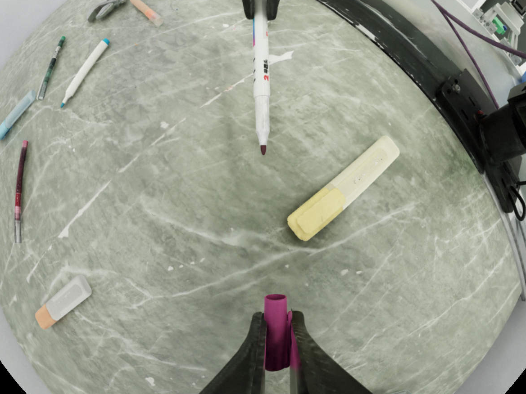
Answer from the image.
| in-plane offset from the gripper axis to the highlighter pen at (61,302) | Left: 21 centimetres, down: 5 centimetres |
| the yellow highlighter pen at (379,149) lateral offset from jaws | Right: 9 centimetres |
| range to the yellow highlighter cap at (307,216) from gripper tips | 8 centimetres |
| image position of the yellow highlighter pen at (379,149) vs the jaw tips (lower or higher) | Higher |
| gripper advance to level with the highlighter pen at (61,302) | 4 centimetres |
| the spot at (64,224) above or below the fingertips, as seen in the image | Above |
